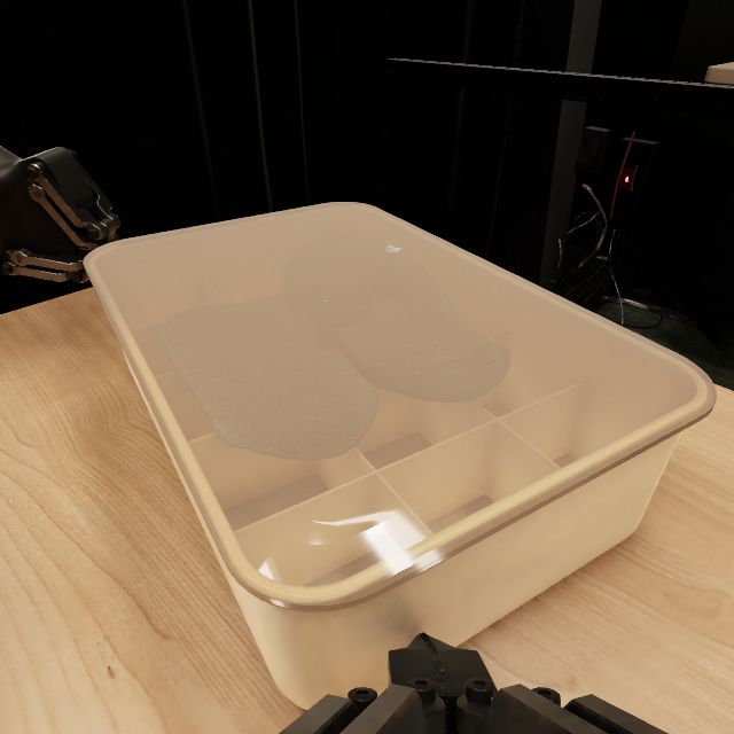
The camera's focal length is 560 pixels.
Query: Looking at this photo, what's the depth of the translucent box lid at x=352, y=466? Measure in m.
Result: 0.18 m, roughly.
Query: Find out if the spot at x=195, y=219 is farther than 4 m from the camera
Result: no
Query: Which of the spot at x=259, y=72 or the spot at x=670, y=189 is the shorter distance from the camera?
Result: The closer one is the spot at x=259, y=72.
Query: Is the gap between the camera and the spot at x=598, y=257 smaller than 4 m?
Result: yes
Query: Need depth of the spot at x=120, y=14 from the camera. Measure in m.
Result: Its depth is about 1.16 m.
